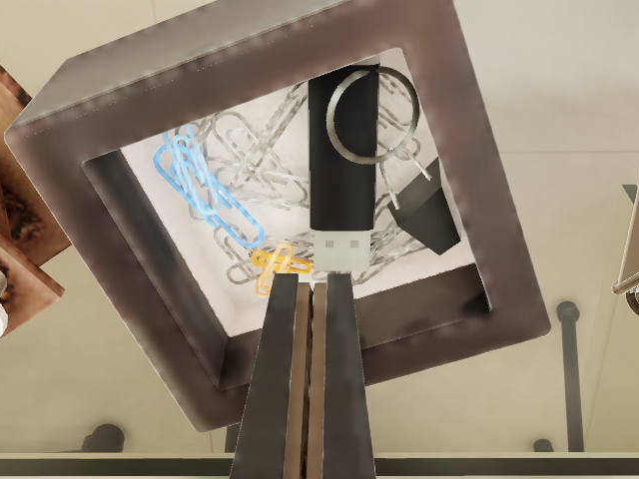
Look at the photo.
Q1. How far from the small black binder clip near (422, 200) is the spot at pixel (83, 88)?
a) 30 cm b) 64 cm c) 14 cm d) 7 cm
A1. d

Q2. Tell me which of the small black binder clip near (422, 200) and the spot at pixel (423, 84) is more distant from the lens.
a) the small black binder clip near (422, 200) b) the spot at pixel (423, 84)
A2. a

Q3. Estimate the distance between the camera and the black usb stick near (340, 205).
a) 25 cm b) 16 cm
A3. b

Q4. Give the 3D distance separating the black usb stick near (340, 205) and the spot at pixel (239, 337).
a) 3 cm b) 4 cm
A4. b

